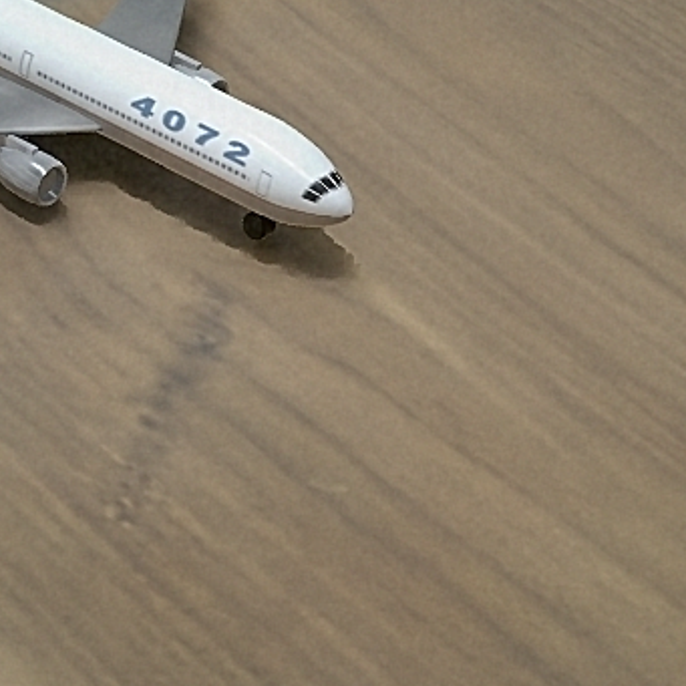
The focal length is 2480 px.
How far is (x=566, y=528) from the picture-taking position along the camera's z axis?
0.388m

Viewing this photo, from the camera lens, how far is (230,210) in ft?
1.487

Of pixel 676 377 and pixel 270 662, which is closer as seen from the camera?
pixel 270 662

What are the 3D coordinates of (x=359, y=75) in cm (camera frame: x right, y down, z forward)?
(0.3, -5.4, 49.9)

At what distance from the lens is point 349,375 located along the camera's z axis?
41.5cm

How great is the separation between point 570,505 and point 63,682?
89 mm

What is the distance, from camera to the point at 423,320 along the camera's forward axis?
1.411ft

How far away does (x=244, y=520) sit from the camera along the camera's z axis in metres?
0.382

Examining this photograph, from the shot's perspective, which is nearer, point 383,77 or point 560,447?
point 560,447

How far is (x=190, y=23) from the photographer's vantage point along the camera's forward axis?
0.510 m

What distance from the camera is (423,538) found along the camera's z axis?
382 mm

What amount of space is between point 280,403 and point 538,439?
4.2cm

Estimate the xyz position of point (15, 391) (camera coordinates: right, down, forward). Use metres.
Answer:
(-0.053, 0.008, 0.403)

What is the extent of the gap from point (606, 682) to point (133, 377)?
9.8cm

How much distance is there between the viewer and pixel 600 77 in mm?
508

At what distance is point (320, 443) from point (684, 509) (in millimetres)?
59

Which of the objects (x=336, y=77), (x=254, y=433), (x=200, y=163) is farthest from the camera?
(x=336, y=77)

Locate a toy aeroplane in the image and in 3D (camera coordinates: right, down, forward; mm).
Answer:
(45, 63), at (-54, -51, 452)
